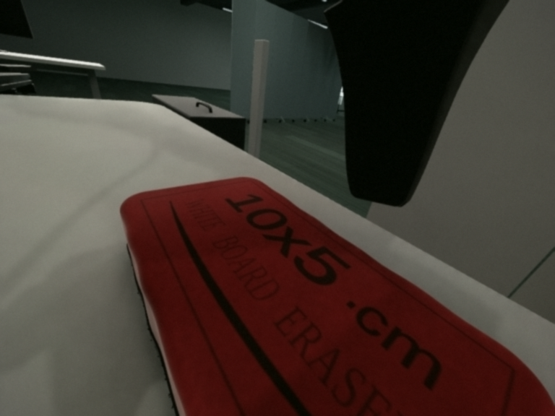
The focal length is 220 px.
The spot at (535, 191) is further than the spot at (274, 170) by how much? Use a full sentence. From the camera, the spot at (535, 191) is more distant than the spot at (274, 170) by 94mm.
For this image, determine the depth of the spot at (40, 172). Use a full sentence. In this image, the depth of the spot at (40, 172) is roughly 126mm.
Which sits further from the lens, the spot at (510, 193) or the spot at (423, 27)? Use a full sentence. Of the spot at (423, 27) and the spot at (510, 193), the more remote from the camera is the spot at (510, 193).
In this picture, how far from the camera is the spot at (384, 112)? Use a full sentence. The camera is separated from the spot at (384, 112) by 73mm.
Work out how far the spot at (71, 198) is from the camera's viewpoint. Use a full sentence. The distance between the lens and the spot at (71, 198) is 108mm.
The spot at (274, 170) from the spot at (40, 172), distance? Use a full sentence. The straight-line distance between the spot at (274, 170) and the spot at (40, 172) is 141mm.
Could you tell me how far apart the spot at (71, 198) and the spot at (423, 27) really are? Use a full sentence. The Euclidean distance from the spot at (71, 198) to the spot at (423, 27) measures 153mm.
